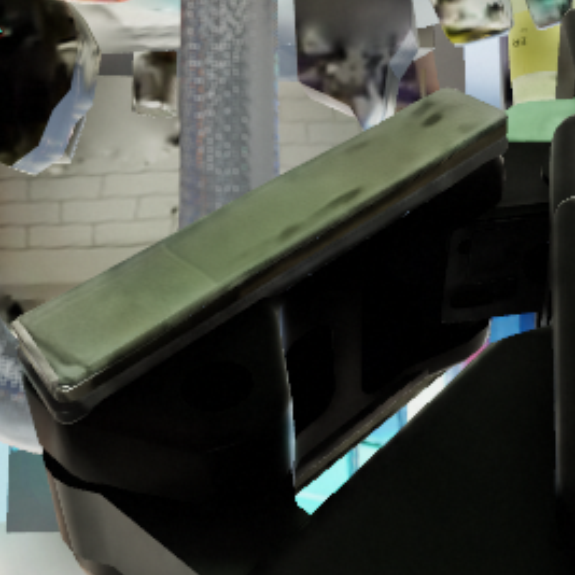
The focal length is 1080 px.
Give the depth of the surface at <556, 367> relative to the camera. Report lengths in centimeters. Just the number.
8.6

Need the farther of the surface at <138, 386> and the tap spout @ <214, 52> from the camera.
tap spout @ <214, 52>

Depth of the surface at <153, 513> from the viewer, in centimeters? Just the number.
9.0

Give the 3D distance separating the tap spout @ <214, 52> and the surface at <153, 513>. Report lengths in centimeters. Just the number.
13.1

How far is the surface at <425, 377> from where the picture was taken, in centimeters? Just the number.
12.6

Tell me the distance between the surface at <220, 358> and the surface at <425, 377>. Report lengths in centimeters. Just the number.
4.1

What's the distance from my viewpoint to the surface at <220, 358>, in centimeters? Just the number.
9.2

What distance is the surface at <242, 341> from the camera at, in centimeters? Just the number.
9.3

